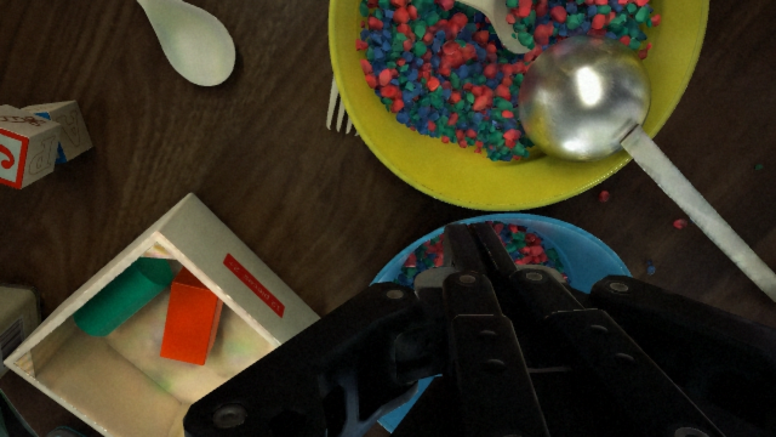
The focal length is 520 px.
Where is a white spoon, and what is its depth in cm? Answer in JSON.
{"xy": [214, 62], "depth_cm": 29.8}
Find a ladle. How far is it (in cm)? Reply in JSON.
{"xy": [597, 91], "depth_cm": 24.4}
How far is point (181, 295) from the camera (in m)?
0.326
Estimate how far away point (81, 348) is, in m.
0.350
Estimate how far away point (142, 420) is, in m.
0.354
